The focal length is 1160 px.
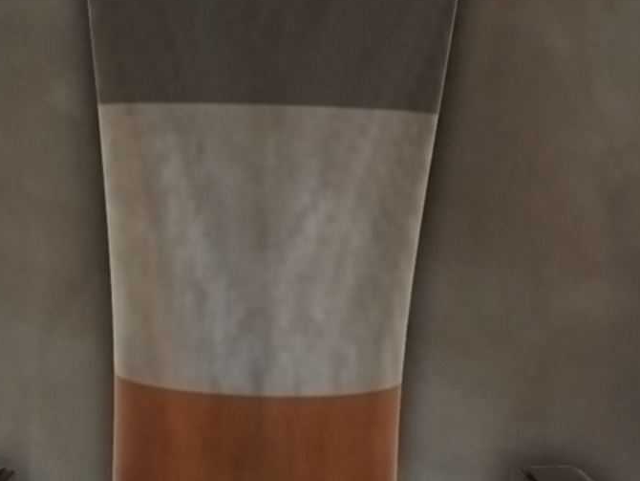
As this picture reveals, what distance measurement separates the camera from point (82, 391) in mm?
139

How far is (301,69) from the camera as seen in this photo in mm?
116

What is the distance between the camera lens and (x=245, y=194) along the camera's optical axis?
112 mm

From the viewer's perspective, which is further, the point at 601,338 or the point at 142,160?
the point at 601,338

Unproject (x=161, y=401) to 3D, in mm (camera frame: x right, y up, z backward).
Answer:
(-15, -15, -111)

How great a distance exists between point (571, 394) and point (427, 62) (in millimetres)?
45

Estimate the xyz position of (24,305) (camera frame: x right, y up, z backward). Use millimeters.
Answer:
(-35, -8, -138)

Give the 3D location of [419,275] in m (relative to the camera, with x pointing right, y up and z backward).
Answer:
(0.012, -0.004, -0.137)

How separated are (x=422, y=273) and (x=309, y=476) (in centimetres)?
3.6

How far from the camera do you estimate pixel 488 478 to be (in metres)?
0.139

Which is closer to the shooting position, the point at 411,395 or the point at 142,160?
the point at 142,160

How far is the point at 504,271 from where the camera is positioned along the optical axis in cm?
13.7

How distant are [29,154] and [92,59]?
1.4 cm

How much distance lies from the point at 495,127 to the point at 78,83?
4.9 centimetres

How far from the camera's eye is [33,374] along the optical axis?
0.139 m

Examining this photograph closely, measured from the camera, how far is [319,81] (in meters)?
0.115

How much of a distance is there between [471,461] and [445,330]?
1.6 cm

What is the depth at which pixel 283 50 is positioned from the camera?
0.381ft

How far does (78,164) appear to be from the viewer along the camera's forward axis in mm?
137

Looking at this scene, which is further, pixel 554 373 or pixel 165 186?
pixel 554 373
